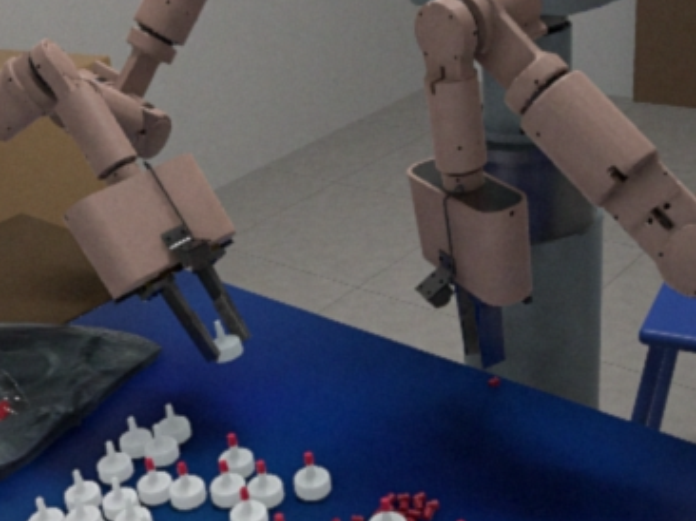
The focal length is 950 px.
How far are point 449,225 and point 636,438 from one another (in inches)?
10.52

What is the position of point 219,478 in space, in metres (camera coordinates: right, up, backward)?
(-0.120, -0.204, -0.884)

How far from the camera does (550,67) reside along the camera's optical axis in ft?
2.594

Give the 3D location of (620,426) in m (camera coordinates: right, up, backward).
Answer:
(0.261, -0.159, -0.920)

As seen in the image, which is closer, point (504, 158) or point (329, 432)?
point (329, 432)

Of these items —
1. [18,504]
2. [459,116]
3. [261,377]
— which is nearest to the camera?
[459,116]

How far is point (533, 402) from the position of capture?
96.9cm

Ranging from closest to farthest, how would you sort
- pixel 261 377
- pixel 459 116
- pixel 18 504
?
pixel 459 116
pixel 18 504
pixel 261 377

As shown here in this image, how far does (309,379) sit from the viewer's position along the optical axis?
3.434ft

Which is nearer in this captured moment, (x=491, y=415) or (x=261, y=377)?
(x=491, y=415)

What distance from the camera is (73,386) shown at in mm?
1040

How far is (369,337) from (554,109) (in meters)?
0.421

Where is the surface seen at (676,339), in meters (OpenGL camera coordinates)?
(0.526, -0.127, -1.551)

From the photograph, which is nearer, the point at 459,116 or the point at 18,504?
the point at 459,116

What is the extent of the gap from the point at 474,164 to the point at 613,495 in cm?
31.4

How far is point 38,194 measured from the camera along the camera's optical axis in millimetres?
2100

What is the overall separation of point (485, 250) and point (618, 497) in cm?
24.3

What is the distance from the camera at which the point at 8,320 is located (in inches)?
48.95

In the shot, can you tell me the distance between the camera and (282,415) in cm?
99.0

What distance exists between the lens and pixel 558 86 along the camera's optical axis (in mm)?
780

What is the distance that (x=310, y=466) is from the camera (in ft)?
2.836

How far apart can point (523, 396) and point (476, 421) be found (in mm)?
64

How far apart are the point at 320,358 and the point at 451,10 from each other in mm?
446
